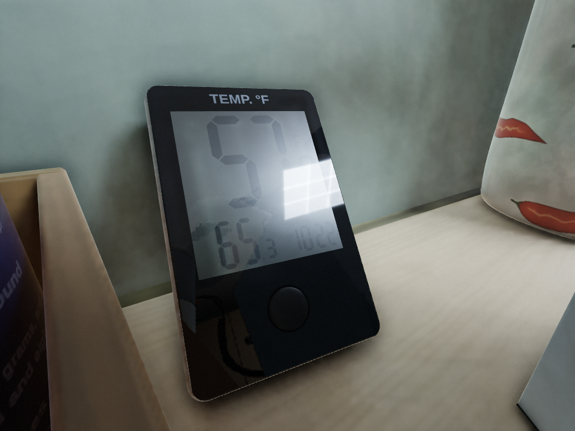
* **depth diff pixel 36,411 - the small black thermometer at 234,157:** -4.5 centimeters
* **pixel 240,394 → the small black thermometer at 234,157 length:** 6.9 centimeters
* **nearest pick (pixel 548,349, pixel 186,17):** Pixel 548,349
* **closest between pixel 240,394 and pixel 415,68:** Pixel 240,394
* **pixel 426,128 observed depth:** 19.1 centimeters
